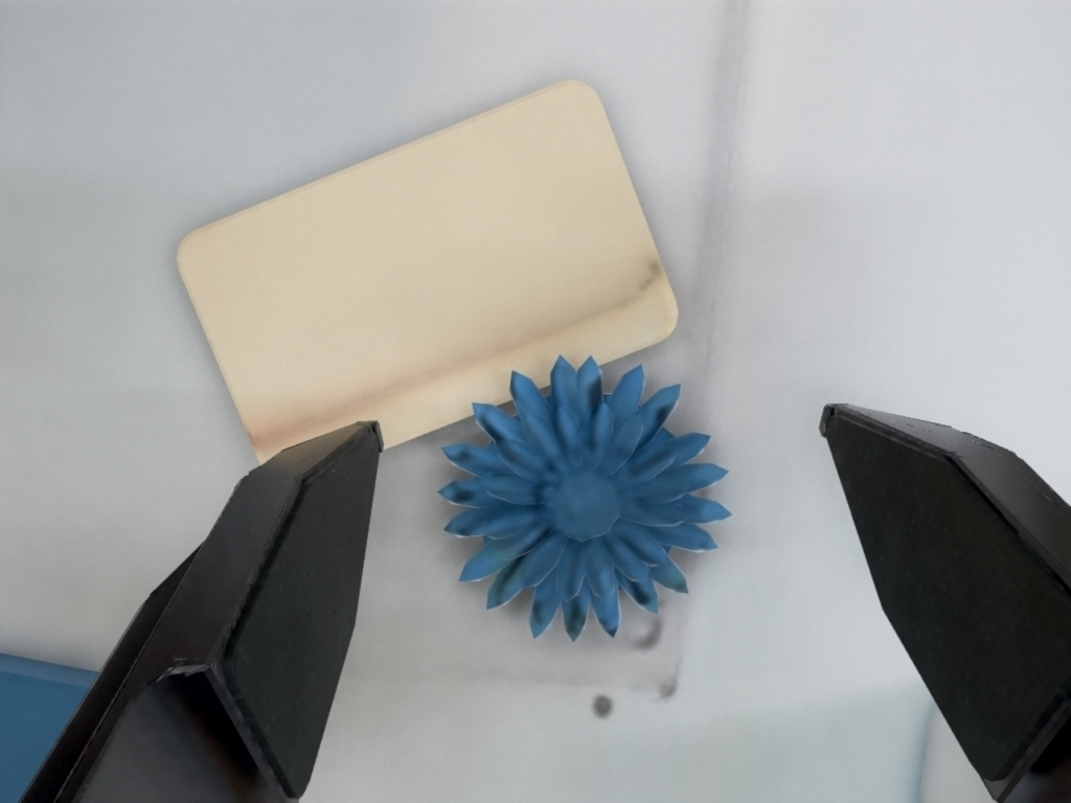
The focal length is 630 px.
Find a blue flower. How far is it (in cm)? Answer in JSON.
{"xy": [610, 467], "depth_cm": 12.3}
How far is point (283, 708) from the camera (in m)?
0.066
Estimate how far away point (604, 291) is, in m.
0.126
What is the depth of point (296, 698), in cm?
6.9
